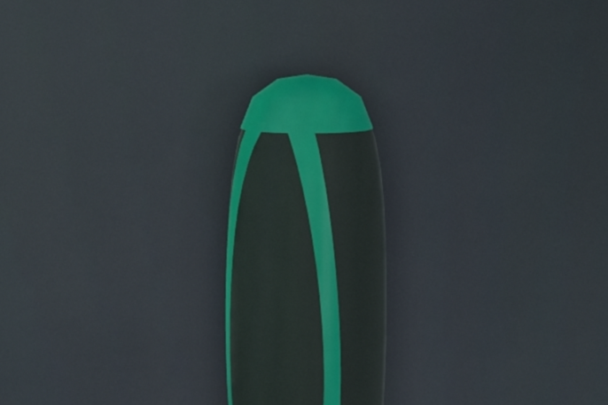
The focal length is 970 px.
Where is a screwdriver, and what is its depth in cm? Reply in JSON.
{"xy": [297, 354], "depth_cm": 11.3}
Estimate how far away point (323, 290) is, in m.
0.112
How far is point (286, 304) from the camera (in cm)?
11.2
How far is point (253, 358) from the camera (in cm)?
11.6
